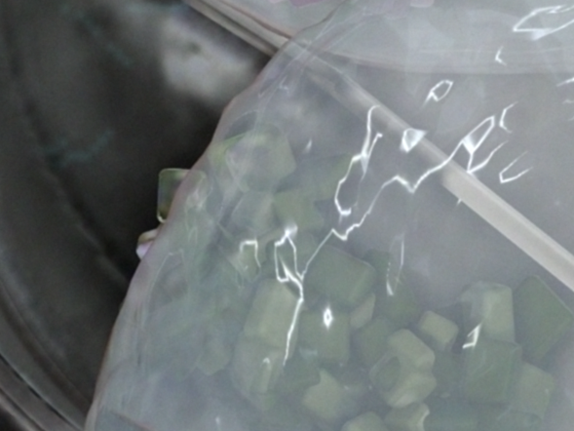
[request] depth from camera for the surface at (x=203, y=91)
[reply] About 62.5 cm.
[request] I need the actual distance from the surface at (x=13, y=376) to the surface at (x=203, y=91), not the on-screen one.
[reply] Roughly 11.3 cm in a straight line.
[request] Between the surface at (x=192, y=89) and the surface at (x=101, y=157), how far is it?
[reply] Around 2.8 cm, point to point.
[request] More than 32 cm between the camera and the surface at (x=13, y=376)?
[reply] Yes
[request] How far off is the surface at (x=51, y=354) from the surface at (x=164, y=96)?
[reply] The distance is about 6.9 cm.
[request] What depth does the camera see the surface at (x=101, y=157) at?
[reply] Estimated at 62.3 cm.
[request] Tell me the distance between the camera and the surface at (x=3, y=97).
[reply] The camera is 62.6 cm from the surface at (x=3, y=97).
